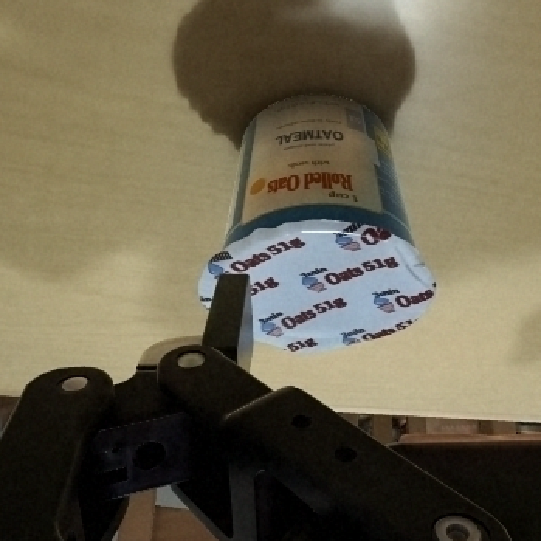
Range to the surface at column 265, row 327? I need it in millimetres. ~288 mm.
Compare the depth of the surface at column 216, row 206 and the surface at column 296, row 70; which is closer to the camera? The surface at column 296, row 70.
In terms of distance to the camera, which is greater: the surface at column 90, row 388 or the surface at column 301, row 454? The surface at column 90, row 388.
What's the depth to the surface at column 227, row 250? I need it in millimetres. ~241 mm.
